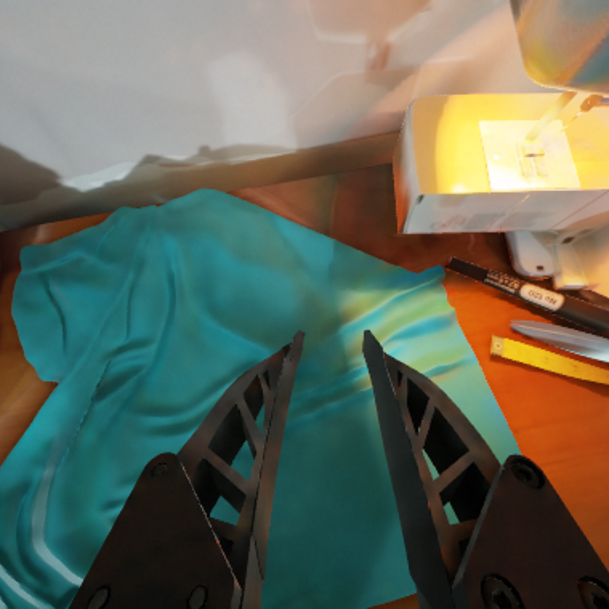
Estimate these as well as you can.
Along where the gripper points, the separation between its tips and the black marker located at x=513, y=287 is 11.3 centimetres.
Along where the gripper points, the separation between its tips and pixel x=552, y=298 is 10.2 centimetres.
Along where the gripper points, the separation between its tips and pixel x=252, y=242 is 16.4 centimetres.
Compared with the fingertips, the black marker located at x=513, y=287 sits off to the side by 17.4 centimetres right.
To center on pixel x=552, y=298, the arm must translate right.
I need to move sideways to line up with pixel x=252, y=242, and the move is 7.2 centimetres left.
